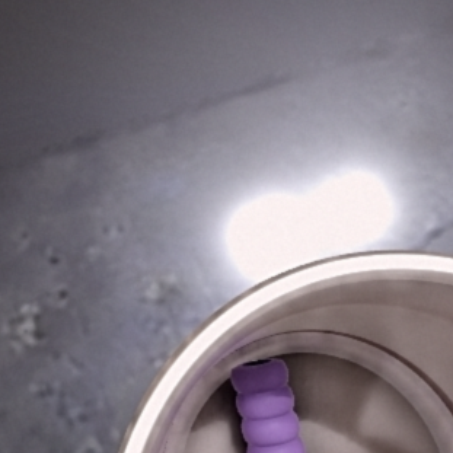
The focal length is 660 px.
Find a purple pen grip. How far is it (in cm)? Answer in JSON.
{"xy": [271, 420], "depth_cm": 15.6}
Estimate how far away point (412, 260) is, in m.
0.097
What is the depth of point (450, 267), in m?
0.096
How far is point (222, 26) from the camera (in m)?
0.221
